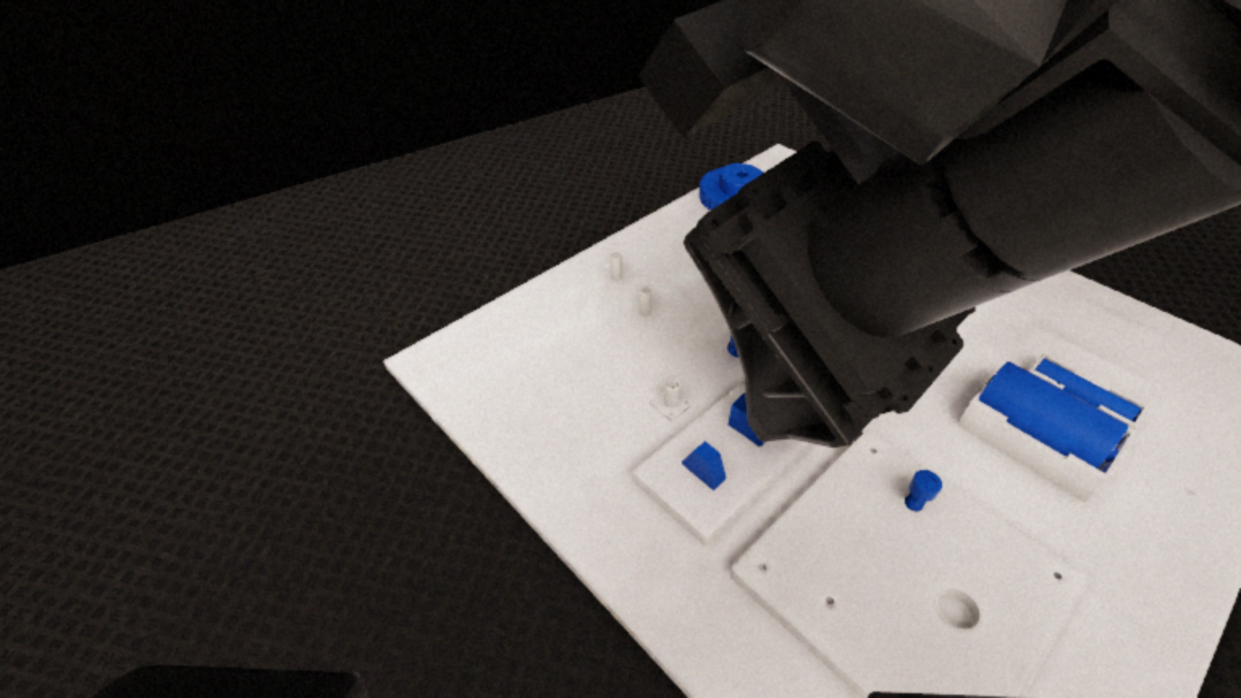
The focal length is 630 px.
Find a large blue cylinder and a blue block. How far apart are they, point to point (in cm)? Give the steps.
Large blue cylinder: at (1097, 438), depth ≈ 29.8 cm
Blue block: at (710, 461), depth ≈ 29.5 cm
Difference across the image ≈ 18.3 cm
Depth difference = 29.8 - 29.5 = 0.3 cm
Total distance = √(difference across the image² + depth difference²) = √(18.3² + 0.3²) = 18.3 cm
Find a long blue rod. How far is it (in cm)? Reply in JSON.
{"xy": [1083, 386], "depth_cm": 34.0}
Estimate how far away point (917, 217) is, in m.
0.182
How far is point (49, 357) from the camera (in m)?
0.390
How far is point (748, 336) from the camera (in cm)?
26.8
